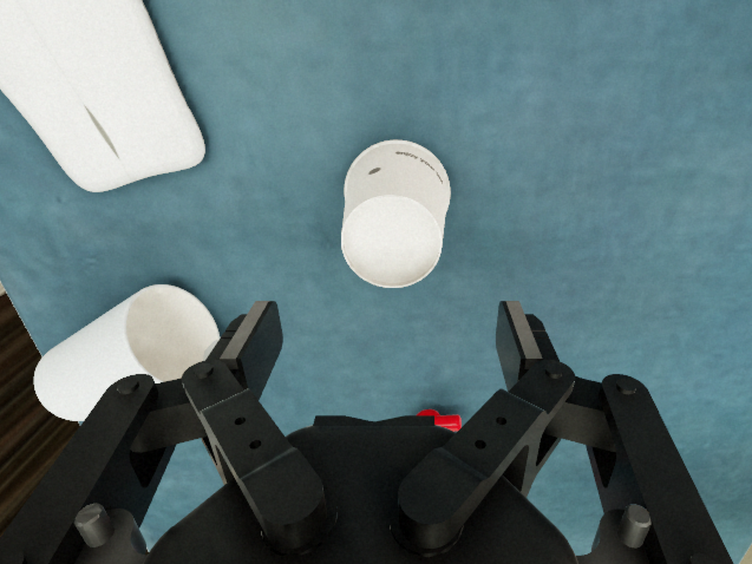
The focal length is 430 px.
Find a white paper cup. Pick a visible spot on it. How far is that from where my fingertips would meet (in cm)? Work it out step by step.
Where the fingertips would meet: pixel (389, 312), depth ≈ 17.4 cm
White paper cup: pixel (374, 246), depth ≈ 23.4 cm
Ahead = object depth − fingertip depth = 23.4 − 17.4 = 6.0 cm
Right of the fingertips ≈ -1.1 cm
Down from the fingertips ≈ -3.2 cm
Distance = √(ahead² + right² + down²) = √(6.0² + (-1.1)² + (-3.2)²) = 6.9 cm
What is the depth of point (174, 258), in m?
0.329
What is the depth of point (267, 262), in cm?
33.1
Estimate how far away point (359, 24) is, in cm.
25.5
